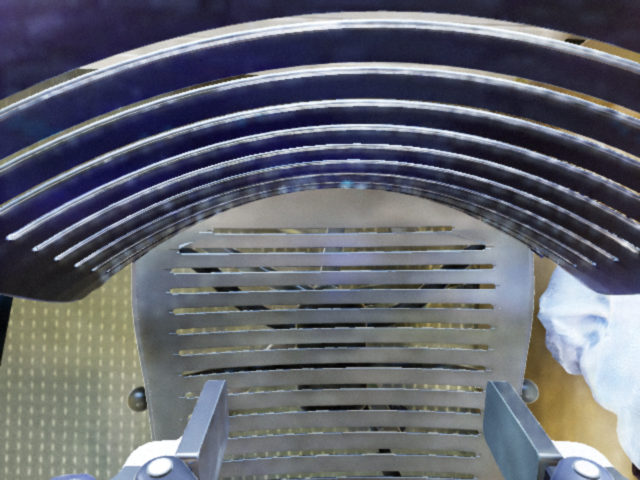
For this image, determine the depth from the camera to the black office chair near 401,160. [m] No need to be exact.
0.29 m
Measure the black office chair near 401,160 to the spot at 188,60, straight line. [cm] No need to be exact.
16 cm
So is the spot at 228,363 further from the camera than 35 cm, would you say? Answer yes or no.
Yes
